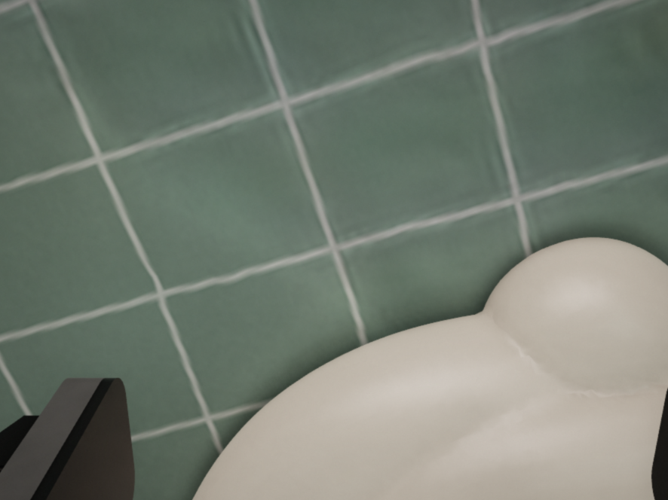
Query: For the spot at (211, 384) and the spot at (500, 16), which is farther from the camera? Answer in a sentence.
Result: Comparing the spot at (500, 16) and the spot at (211, 384), the more distant object is the spot at (211, 384).
Query: For the spot at (608, 423) and the spot at (422, 270), which is farther from the camera? Answer in a sentence.
Result: Comparing the spot at (422, 270) and the spot at (608, 423), the more distant object is the spot at (422, 270).
Query: Determine whether the spot at (437, 346) is located at a distance greater than 10 cm from the camera.
Result: yes
Query: In this picture, how far from the camera is the spot at (610, 320)? Give it in centimeters. Answer in a sentence.
Result: The camera's distance to the spot at (610, 320) comes out to 15.6 cm.
Query: What's the depth to the spot at (115, 162)? Give it in centimeters. Answer in a sentence.
Result: From the lens, the spot at (115, 162) is about 16.9 cm away.
Query: Could you tell me how far apart the spot at (610, 320) and the spot at (500, 16) really are? Give it in centimeters. Answer in a sentence.
Result: Measured in 3D, the distance from the spot at (610, 320) to the spot at (500, 16) is 7.3 cm.
